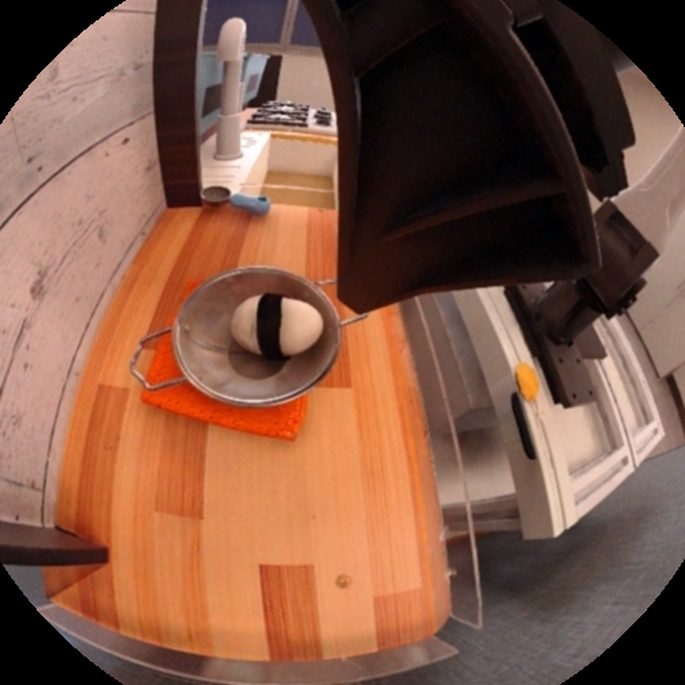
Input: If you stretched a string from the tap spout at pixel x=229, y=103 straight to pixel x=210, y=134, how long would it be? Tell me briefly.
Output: I'd say 0.174 metres.
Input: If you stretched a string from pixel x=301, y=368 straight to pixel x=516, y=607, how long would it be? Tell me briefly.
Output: I'd say 0.370 metres.
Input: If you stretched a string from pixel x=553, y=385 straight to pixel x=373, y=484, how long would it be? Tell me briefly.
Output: I'd say 0.210 metres.
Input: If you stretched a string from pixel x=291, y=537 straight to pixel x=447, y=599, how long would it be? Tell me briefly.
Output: I'd say 0.107 metres.
